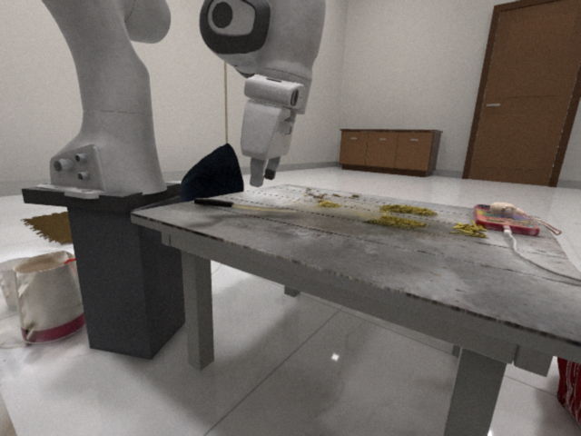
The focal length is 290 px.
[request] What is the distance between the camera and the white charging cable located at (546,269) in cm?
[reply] 30.2 cm
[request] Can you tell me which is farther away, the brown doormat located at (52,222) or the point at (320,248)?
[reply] the brown doormat located at (52,222)
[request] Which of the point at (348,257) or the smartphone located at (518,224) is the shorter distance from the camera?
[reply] the point at (348,257)
